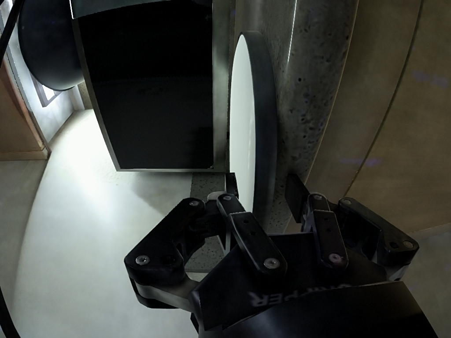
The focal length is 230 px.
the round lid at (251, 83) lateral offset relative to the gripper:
left by 0.008 m
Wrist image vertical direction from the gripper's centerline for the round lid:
up
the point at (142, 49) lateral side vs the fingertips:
left
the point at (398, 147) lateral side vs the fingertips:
right
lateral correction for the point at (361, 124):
right by 0.098 m
